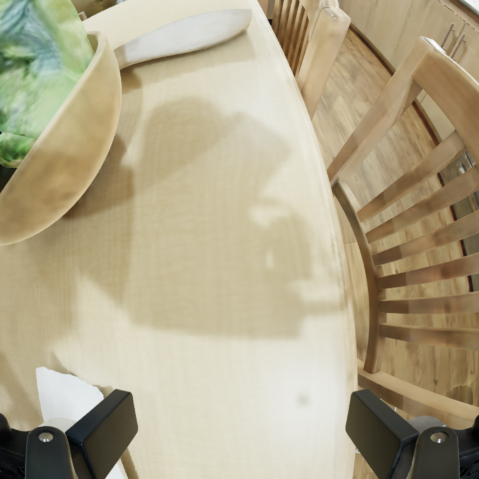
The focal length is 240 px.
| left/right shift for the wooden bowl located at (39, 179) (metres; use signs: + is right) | -0.149 |
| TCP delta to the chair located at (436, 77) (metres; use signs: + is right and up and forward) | [0.217, 0.258, 0.033] |
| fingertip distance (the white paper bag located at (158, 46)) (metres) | 0.422 |
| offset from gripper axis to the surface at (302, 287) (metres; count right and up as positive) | [0.054, 0.046] |
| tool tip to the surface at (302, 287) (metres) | 0.128 |
